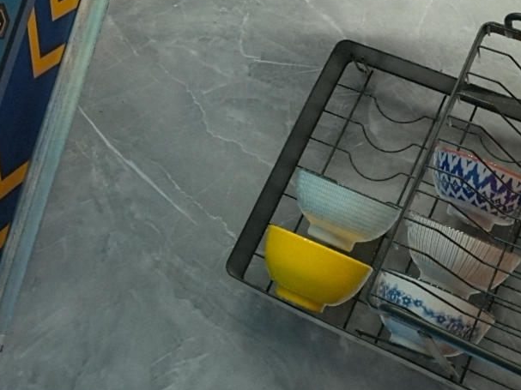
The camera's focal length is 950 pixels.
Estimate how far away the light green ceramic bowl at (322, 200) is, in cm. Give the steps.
True span ≈ 9.3 cm
Opposite edges: (297, 198), (383, 233)
Apparent span = √((383 − 297)² + (233 − 198)²) = 93 px
Distance from the camera = focal length × true span / apparent span = 950 × 9.3 / 93 = 95.0 cm
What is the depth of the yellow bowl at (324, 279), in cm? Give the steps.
True span ≈ 9.6 cm
Opposite edges: (264, 255), (355, 294)
Apparent span = √((355 − 264)² + (294 − 255)²) = 99 px
Distance from the camera = focal length × true span / apparent span = 950 × 9.6 / 99 = 92.1 cm
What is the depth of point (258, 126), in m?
1.100
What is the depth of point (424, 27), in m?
1.112
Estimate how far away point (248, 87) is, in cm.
112.7
